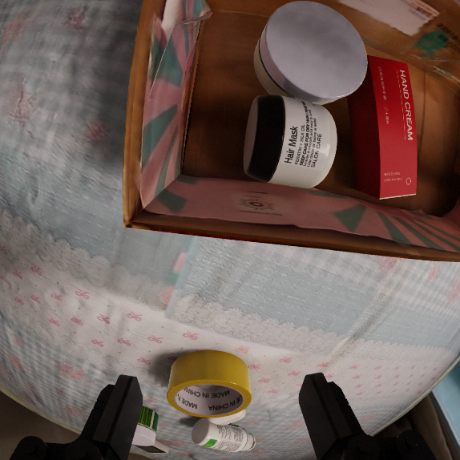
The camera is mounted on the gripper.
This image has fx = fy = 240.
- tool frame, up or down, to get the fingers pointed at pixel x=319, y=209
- You'd move up.
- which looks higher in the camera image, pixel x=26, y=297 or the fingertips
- Pixel x=26, y=297 is higher in the camera image.
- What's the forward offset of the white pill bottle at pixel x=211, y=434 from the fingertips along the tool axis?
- 11.2 centimetres or so.
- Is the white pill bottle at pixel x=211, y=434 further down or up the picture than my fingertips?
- The white pill bottle at pixel x=211, y=434 is further down in the picture.
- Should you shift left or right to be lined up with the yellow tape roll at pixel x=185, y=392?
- Left, as far as I can tell.
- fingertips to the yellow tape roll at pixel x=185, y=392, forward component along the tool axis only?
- 12.0 centimetres ahead.
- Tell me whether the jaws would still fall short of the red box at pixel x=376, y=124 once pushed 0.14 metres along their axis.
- no
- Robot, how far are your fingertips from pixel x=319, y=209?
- Estimated at 10.2 centimetres.
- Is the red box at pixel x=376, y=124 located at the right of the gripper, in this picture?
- yes
